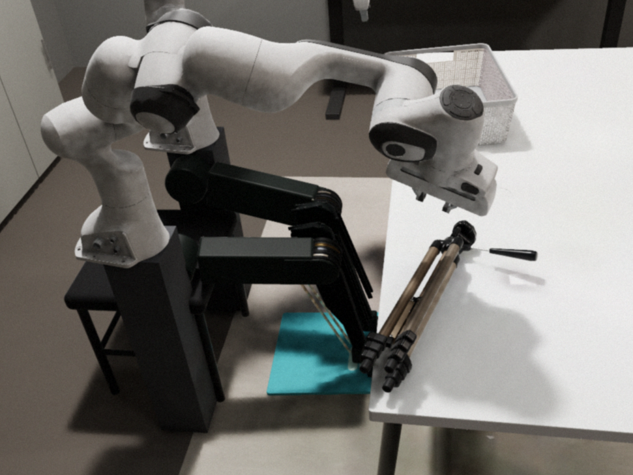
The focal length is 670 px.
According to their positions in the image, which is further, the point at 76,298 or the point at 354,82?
the point at 76,298

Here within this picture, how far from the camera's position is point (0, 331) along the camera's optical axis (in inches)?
91.17

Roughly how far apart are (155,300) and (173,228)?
0.593 feet

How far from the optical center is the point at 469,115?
1034 millimetres

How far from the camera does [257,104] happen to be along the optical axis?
105.5 cm

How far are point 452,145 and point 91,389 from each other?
1495 millimetres

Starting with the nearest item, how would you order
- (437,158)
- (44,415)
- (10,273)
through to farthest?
(437,158) → (44,415) → (10,273)

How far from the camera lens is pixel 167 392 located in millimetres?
1820

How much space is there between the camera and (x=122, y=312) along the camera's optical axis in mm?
1644

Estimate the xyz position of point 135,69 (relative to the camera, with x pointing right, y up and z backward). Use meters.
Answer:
(-0.304, 0.283, -1.116)

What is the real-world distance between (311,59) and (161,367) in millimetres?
1013

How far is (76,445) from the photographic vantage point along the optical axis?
1.914 m

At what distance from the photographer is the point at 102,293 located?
177.9 centimetres

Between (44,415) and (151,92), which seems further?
(44,415)

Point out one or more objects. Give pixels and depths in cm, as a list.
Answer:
- grey rectangular container (490, 79): 191.2 cm
- tripod (402, 318): 120.7 cm

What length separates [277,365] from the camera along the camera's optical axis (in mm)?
2086

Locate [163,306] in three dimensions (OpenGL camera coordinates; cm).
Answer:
(-37.0, -16.8, -161.2)

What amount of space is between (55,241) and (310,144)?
48.39 inches
